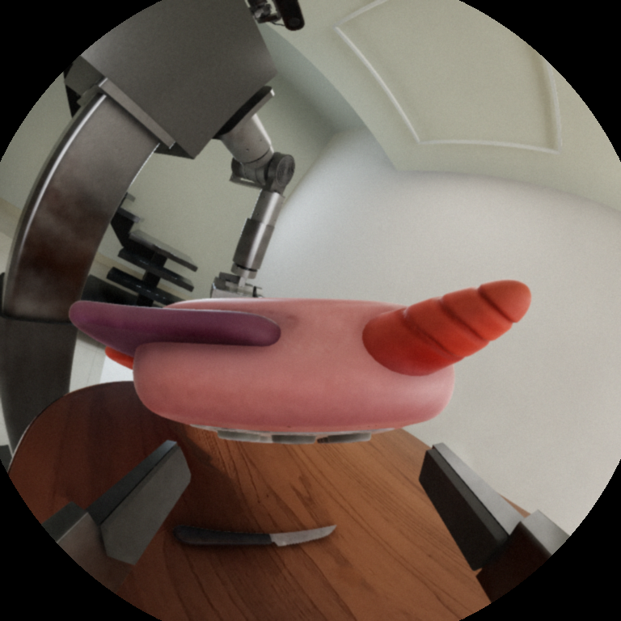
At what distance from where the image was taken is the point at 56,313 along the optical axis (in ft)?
0.69

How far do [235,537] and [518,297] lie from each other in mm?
254

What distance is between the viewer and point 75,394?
163 mm

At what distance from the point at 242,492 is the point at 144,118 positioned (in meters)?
0.49

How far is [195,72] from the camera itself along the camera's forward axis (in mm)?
189

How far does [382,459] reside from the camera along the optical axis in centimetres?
45.3

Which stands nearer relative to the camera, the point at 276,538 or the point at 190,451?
the point at 276,538

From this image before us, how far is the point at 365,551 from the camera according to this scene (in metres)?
0.18

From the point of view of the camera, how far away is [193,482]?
0.18 m

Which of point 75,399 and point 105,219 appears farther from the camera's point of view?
point 105,219

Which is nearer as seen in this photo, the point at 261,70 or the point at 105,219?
the point at 105,219

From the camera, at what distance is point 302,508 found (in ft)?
0.73

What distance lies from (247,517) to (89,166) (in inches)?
17.94

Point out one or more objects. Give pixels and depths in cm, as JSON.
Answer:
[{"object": "pink toy phone", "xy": [176, 353], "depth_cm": 2.9}, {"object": "black handled knife", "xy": [187, 531], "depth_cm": 11.7}]

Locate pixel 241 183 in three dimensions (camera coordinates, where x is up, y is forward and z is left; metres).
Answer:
(0.356, 0.579, 0.193)

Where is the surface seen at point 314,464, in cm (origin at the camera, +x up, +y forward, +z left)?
(-25.3, 33.3, -0.7)

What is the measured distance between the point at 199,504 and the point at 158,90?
19.48 inches

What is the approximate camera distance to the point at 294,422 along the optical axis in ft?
0.10
